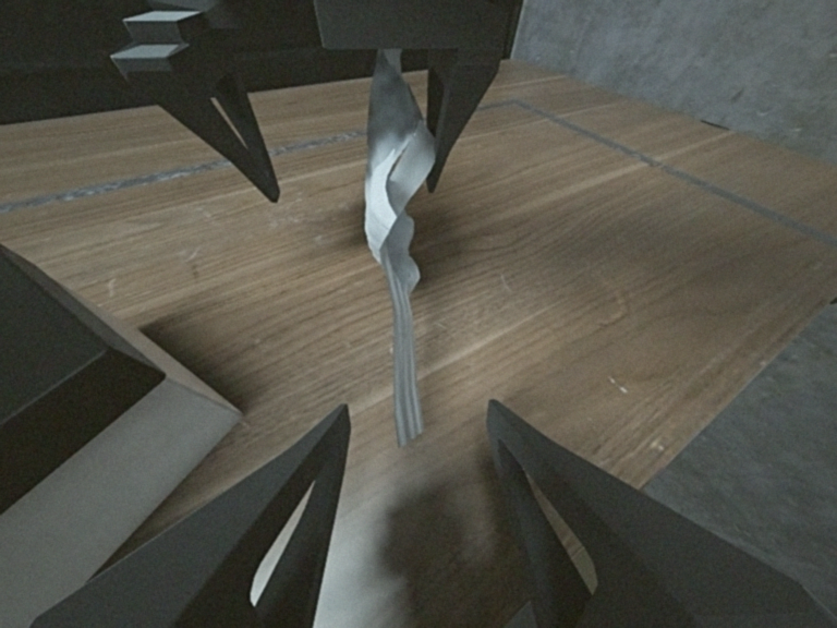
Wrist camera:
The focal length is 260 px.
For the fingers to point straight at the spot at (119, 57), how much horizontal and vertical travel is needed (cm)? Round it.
I'd say 11 cm to the left and 13 cm up.

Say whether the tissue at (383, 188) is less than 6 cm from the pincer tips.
no

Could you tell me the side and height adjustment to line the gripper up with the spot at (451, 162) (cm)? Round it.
Just 5 cm to the right and 13 cm up.

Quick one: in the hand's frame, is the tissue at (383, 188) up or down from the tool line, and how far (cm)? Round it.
For the arm to point straight at the tissue at (383, 188), its up/down shift in the gripper frame is 9 cm up.

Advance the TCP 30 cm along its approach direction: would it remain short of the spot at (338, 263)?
no

